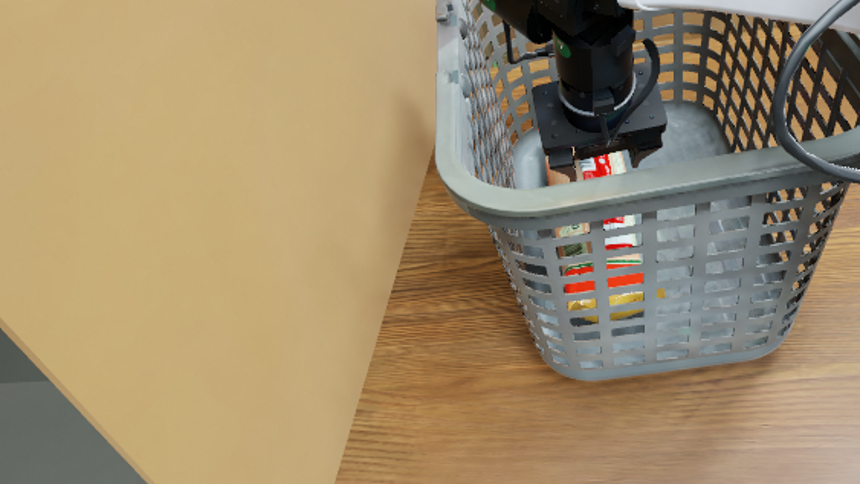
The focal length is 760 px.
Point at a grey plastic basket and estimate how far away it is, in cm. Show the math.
Pixel: (720, 197)
Edges: (438, 176), (838, 213)
Size in the image = sqrt((838 - 438)**2 + (213 - 176)**2) = 402 px
Actual size ~ 26.9 cm
Distance from the camera = focal length * actual size / size in the image = 760 * 26.9 / 402 = 50.9 cm
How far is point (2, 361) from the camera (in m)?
2.024
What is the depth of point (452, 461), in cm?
67.5
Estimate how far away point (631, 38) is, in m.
0.524
